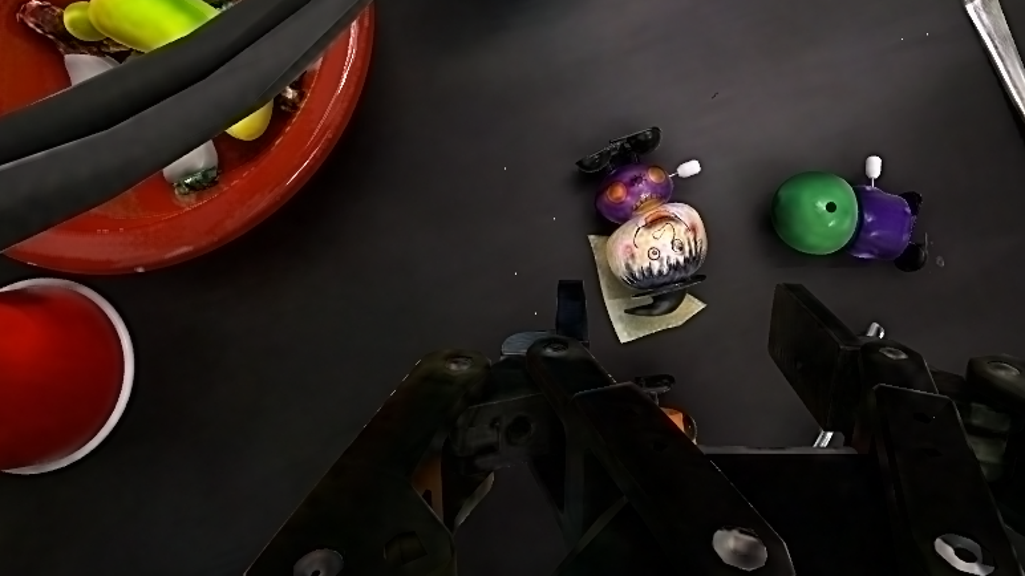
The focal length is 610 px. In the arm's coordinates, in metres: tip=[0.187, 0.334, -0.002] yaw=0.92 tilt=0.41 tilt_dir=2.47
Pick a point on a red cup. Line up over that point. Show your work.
Red cup: at (47, 398)
Where the gripper would land: (628, 302)
Error right in the image ≈ -0.213 m
Error up in the image ≈ -0.034 m
Image right, in the arm's axes = (cos(yaw), sin(yaw)) = (cos(0.92), sin(0.92)) = (0.606, 0.796)
Image up, in the arm's axes = (-sin(yaw), cos(yaw)) = (-0.796, 0.606)
Move = error right · image right + error up · image up = -0.213 · (0.606, 0.796) + (-0.034) · (-0.796, 0.606) = (-0.102, -0.190) m
Target = tip + move = (0.187, 0.334) + (-0.102, -0.190) = (0.085, 0.144) m
Length of the move = √((-0.102)² + (-0.190)²) = 0.216 m
Lined up before moving (within 0.02 m)? 0.216 ≥ 0.02, so no
